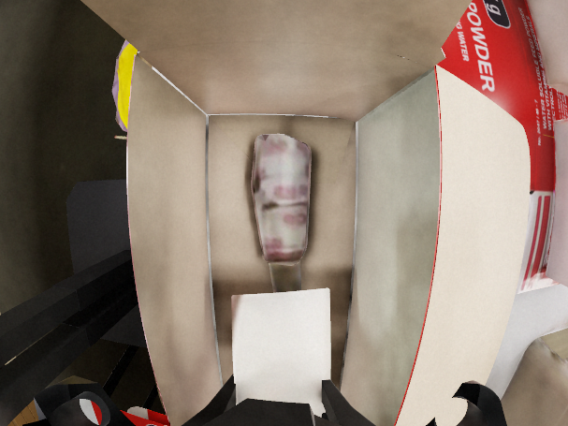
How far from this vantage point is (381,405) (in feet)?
0.333

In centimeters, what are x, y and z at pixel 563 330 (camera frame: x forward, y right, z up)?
(18.3, 32.7, -13.1)

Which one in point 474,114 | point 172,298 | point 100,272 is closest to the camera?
point 474,114

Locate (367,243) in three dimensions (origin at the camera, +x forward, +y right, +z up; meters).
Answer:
(0.145, 0.045, -0.016)

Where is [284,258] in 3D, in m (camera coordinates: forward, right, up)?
(0.156, 0.001, -0.026)

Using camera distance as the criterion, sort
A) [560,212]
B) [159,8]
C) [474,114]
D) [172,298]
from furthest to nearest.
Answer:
1. [560,212]
2. [172,298]
3. [474,114]
4. [159,8]

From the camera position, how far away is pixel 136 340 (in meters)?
0.841

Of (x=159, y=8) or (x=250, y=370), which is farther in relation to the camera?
(x=250, y=370)

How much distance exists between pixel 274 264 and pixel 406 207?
0.091 meters

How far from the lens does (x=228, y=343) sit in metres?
0.175

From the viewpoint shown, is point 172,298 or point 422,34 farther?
point 172,298

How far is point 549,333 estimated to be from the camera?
7.25 inches

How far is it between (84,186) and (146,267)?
946 millimetres

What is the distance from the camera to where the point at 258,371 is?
4.20 inches

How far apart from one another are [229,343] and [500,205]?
0.181 metres

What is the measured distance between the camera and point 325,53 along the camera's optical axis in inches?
2.94

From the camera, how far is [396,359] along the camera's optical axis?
0.313 feet

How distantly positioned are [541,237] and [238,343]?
234 mm

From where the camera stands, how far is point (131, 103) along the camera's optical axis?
0.230 feet

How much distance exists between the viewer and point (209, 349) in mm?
156

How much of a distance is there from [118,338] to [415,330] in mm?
1098

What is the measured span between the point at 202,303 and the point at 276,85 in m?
0.121

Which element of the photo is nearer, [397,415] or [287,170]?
[397,415]
